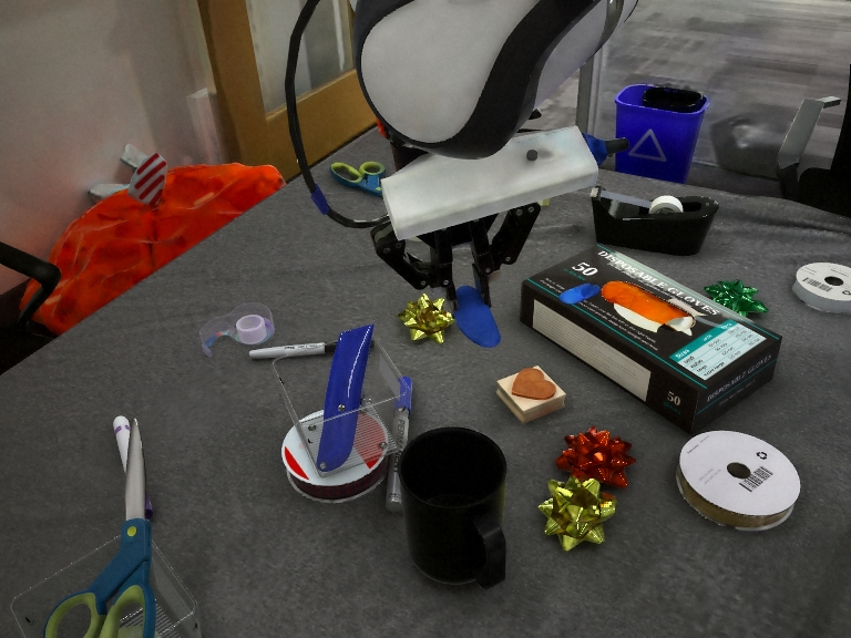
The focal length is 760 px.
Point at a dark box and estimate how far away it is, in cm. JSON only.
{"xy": [686, 373], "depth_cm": 71.5}
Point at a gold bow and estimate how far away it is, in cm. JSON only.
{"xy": [575, 520], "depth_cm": 62.9}
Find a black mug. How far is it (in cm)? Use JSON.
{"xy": [471, 516], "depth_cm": 54.8}
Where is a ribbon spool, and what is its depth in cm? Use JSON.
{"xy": [741, 495], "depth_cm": 64.1}
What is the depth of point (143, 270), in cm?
176.5
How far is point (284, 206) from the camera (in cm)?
114.1
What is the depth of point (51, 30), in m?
2.039
